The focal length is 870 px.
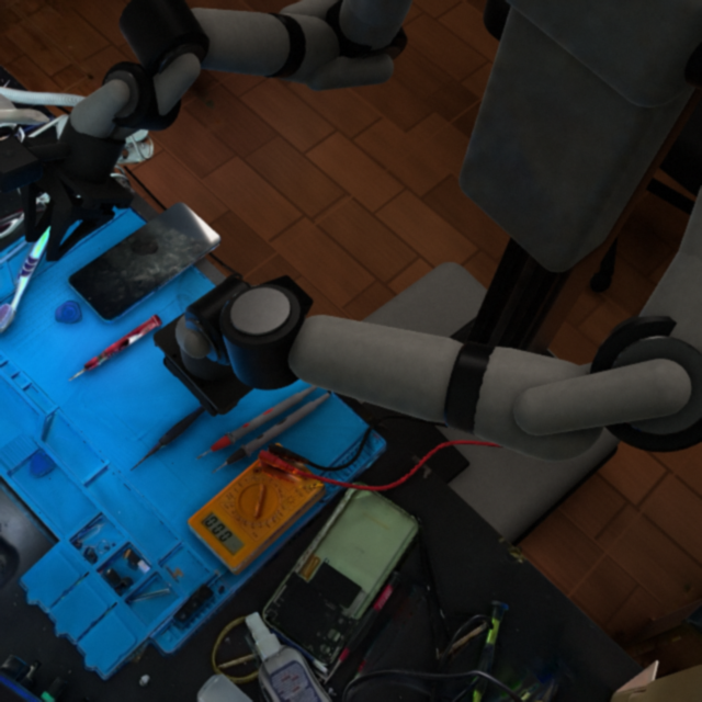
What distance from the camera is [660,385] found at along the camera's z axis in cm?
52.6

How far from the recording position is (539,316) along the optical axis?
4.111 feet

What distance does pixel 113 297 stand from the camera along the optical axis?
0.935 metres

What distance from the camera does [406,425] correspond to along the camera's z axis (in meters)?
1.489

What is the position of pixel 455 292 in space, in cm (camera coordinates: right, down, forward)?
(19.6, -11.0, 163.1)

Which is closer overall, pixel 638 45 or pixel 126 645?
pixel 638 45

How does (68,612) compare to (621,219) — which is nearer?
(68,612)

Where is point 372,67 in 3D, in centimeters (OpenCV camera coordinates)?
(2.4, -31.5, 96.5)

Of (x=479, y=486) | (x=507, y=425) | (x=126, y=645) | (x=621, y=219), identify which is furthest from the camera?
(x=479, y=486)

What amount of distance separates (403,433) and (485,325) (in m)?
0.244

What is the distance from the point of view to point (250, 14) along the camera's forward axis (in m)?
0.853

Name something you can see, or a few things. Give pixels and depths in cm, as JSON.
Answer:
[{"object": "opened green phone", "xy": [381, 533], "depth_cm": 84.7}, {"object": "red screwdriver", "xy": [146, 329], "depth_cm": 92.0}, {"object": "yellow multimeter", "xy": [256, 510], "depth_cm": 81.6}]

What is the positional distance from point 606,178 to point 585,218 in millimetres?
63

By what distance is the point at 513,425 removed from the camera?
582 mm

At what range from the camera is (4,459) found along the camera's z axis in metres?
0.846

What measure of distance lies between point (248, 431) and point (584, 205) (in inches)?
15.77

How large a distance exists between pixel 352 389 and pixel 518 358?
12.0 cm

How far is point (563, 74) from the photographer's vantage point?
0.770m
